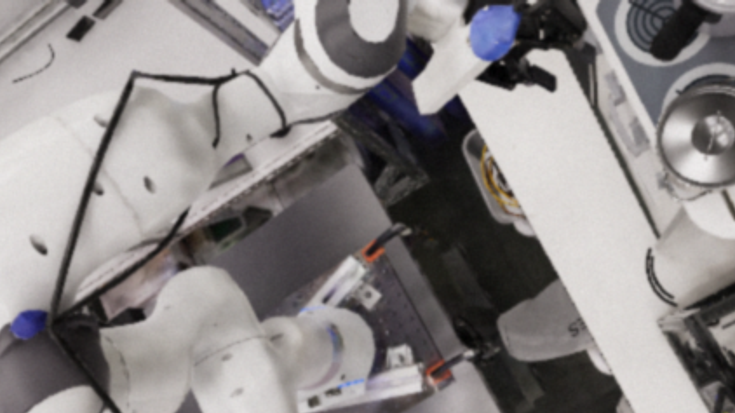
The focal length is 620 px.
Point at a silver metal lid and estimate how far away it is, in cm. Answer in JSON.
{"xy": [708, 119], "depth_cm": 69.2}
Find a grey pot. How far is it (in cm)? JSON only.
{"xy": [678, 33], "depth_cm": 68.6}
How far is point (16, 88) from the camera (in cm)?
193.3
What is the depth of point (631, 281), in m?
1.254
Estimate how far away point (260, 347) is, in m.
0.766
